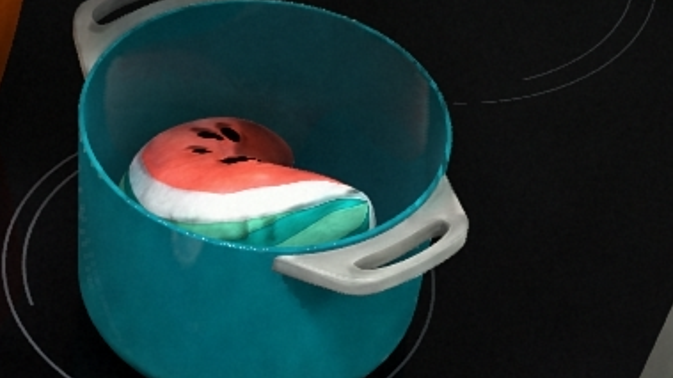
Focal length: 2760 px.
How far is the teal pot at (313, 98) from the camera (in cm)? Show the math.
Real size ~ 11.1 cm
Edge pixels: (78, 191), (449, 183)
Apparent size = sqrt((449 - 78)**2 + (191 - 183)**2) = 371 px
Depth = focal length * real size / apparent size = 2760 * 11.1 / 371 = 82.6 cm
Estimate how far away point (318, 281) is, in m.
0.798
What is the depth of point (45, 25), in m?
0.977
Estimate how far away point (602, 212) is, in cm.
94.5
